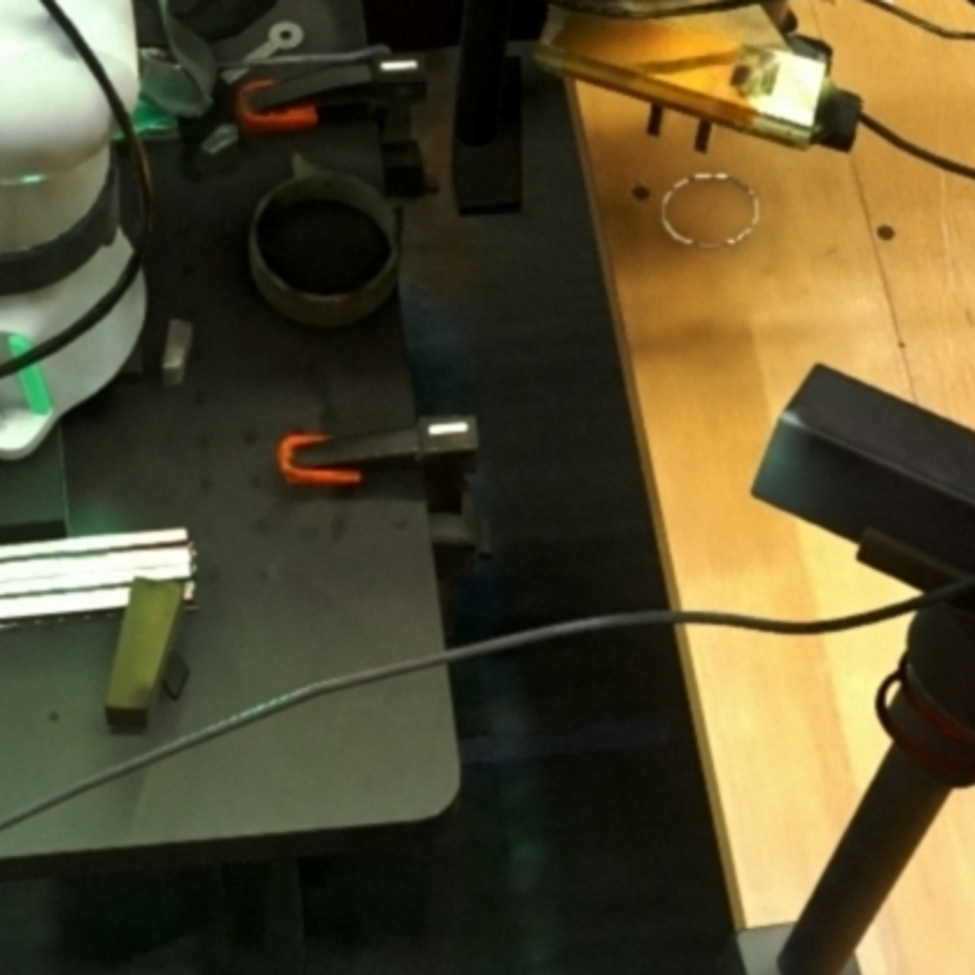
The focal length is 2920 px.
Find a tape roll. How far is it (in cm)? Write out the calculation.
Position in the image: (302, 192)
Endpoints: (254, 212), (396, 283)
Size in the image = sqrt((396 - 254)**2 + (283 - 212)**2) = 159 px
True size ~ 8.7 cm
Distance from the camera = focal length * true size / size in the image = 2920 * 8.7 / 159 = 159.8 cm
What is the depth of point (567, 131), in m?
2.646
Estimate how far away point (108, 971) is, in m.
2.266
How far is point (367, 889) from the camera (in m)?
2.289
